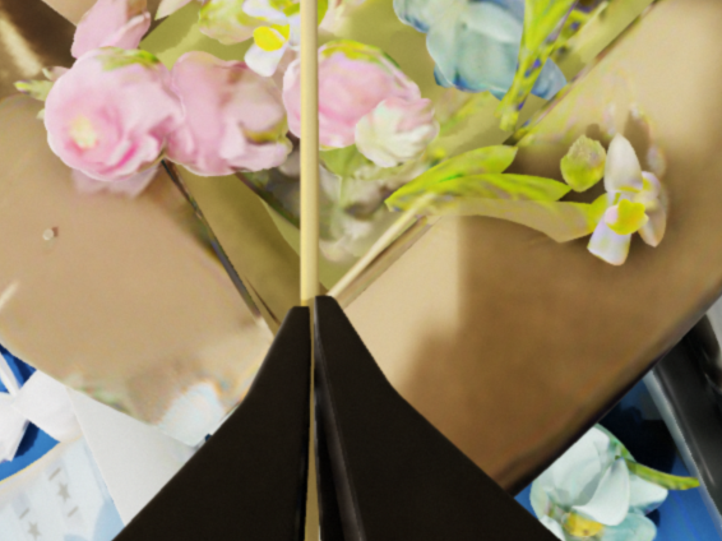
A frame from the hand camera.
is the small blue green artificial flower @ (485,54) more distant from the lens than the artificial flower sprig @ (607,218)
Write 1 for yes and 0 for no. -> 1
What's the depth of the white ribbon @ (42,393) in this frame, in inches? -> Roughly 12.2 inches
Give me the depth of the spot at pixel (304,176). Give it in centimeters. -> Roughly 11.2 centimeters
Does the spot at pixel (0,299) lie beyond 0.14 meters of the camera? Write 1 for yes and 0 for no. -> 1
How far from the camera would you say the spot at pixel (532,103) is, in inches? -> Roughly 9.4 inches
